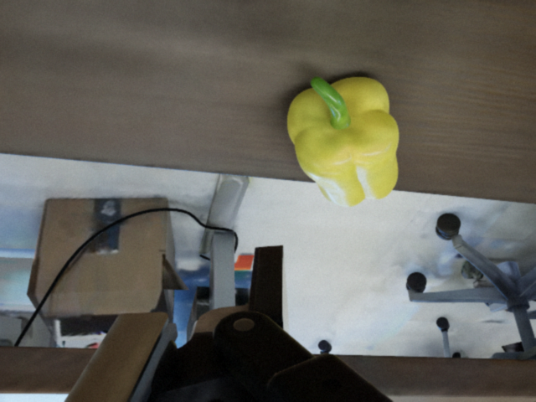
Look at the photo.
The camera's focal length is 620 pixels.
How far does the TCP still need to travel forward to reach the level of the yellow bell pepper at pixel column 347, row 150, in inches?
3.5 in
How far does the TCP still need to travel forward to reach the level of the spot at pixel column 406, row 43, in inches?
4.3 in
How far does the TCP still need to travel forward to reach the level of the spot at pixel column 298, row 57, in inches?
4.3 in
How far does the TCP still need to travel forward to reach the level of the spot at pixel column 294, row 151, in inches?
5.9 in
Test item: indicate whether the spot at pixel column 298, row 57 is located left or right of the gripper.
left
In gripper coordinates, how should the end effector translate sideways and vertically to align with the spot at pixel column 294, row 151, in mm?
left by 30 mm / down by 11 mm
